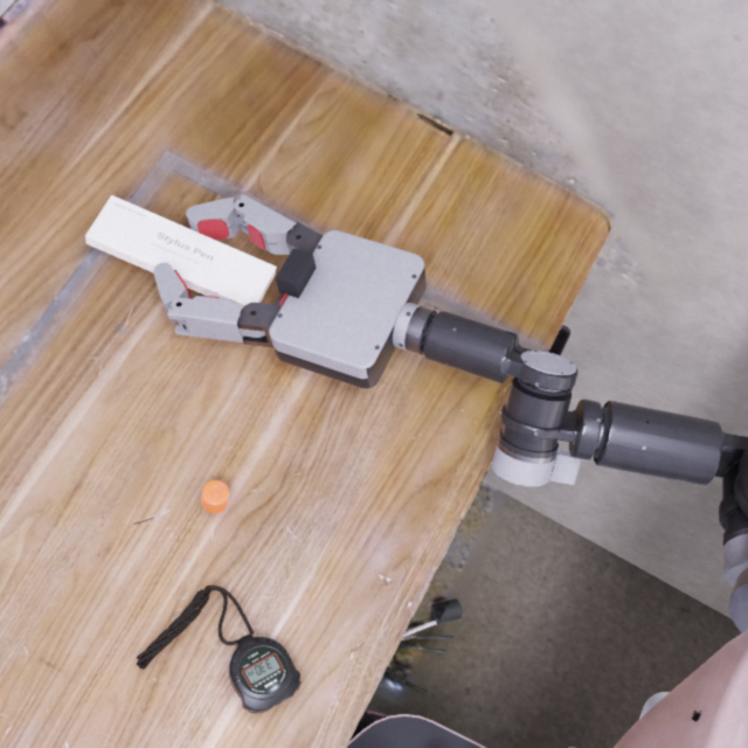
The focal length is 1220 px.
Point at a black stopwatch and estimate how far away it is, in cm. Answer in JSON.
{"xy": [257, 657], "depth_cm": 115.2}
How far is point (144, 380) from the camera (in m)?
1.269
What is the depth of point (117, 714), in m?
1.123
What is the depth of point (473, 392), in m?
1.344
